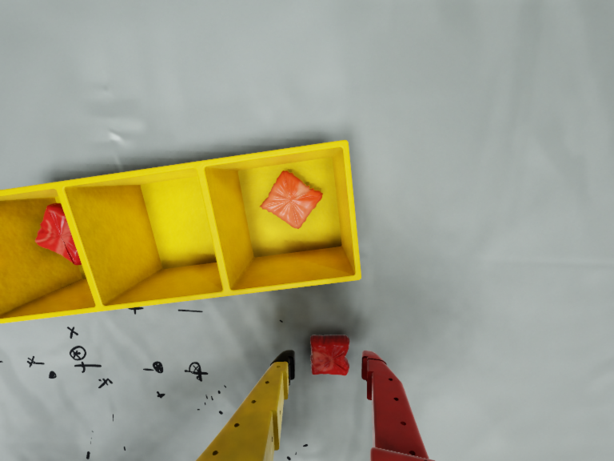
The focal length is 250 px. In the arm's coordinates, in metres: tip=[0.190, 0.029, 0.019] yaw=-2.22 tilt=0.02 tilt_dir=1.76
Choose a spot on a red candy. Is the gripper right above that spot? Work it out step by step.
Red candy: at (325, 346)
Where the gripper would land: (320, 347)
Gap right in the picture ≈ 0.002 m
Gap up in the picture ≈ 0.002 m
Picture right, in the arm's axes = (cos(yaw), sin(yaw)) = (cos(-2.22), sin(-2.22)) = (-0.605, -0.797)
Picture up, in the arm's axes = (-sin(yaw), cos(yaw)) = (0.797, -0.605)
Move = gap right × picture right + gap up × picture up = 0.002 × (-0.605, -0.797) + 0.002 × (0.797, -0.605) = (0.000, -0.003) m
Goal = tip + move = (0.190, 0.029) + (0.000, -0.003) = (0.190, 0.026) m
Length of the move = √(0.000² + (-0.003)²) = 0.003 m
Lined up (within 0.02 m)? 0.003 < 0.02, so yes
